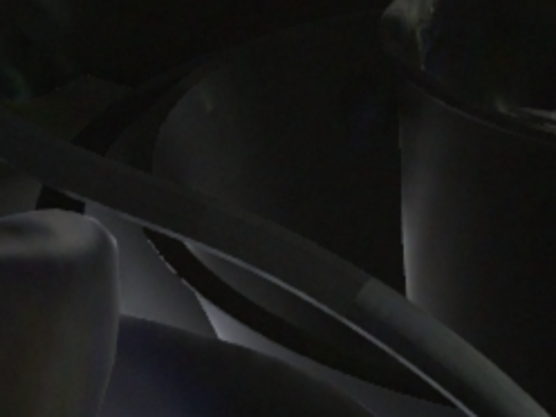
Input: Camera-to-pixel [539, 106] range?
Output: Looks like 44.9 centimeters.
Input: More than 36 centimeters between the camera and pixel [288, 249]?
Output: No
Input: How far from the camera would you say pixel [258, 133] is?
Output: It's about 46.4 centimeters away.
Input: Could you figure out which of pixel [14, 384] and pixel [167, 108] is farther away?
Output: Looks like pixel [167, 108].
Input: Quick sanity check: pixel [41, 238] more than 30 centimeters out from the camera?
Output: No
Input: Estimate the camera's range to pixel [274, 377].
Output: That's 22.2 centimeters.
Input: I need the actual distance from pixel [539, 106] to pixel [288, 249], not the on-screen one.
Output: Close to 22.7 centimeters.
